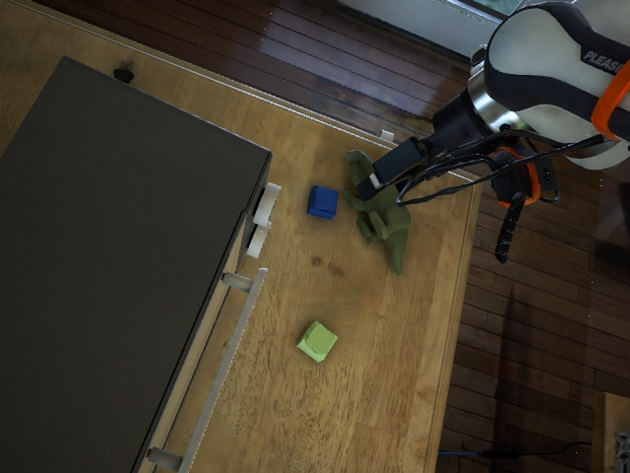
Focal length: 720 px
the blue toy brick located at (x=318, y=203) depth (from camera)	86.2 centimetres
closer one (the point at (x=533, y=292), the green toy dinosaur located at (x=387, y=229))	The green toy dinosaur located at (x=387, y=229)
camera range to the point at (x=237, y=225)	62.5 centimetres
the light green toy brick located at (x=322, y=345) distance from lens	80.4 centimetres
